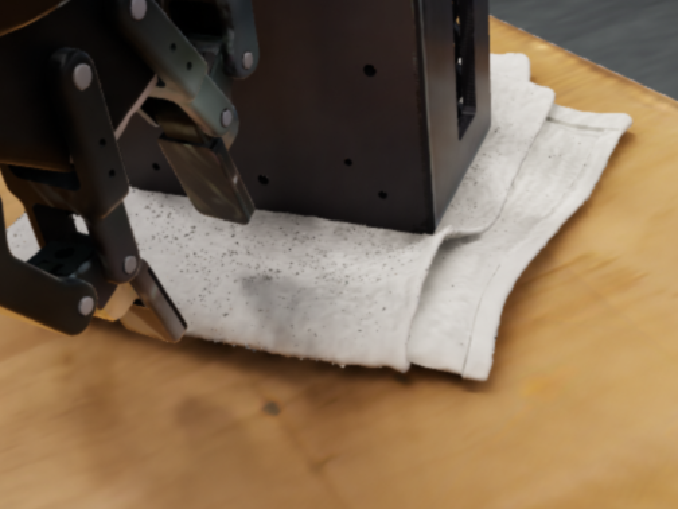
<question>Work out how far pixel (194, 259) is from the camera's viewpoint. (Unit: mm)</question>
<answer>340 mm</answer>
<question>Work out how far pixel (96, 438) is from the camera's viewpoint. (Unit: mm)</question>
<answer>295 mm</answer>
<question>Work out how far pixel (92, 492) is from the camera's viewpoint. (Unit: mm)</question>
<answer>278 mm</answer>
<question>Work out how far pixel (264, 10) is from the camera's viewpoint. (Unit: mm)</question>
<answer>315 mm</answer>
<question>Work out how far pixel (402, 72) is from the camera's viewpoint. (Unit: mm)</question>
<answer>309 mm</answer>
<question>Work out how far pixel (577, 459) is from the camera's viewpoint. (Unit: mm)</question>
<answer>268 mm</answer>
